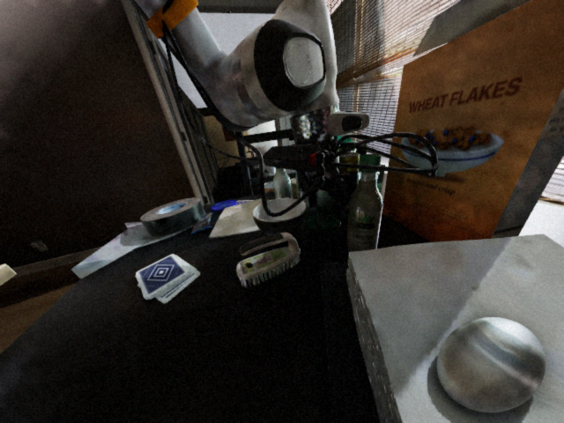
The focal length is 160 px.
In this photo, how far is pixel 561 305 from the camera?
4.16 inches

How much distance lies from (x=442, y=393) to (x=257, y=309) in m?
0.180

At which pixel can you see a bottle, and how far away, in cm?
(367, 196), 23.7 cm

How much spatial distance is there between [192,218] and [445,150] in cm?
54.3

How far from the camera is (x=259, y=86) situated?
0.187m

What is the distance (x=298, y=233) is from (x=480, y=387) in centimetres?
30.3

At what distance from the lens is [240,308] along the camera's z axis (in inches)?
8.74

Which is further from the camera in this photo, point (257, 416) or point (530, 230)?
point (530, 230)

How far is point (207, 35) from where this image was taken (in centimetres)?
22.7

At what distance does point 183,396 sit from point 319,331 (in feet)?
0.461

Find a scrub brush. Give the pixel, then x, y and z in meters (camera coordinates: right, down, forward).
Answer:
(278, 255), at (-0.006, 0.071, 0.268)

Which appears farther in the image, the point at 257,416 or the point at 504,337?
the point at 257,416

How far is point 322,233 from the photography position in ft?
1.182

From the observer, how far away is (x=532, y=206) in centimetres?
20.0

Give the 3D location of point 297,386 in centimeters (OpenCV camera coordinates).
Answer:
(1.4, 15.6, 14.7)

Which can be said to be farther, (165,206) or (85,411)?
(165,206)

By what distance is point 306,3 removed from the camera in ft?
0.668

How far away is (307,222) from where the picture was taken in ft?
1.301

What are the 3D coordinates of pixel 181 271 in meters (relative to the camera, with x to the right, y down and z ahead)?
(-0.176, 0.105, 0.287)
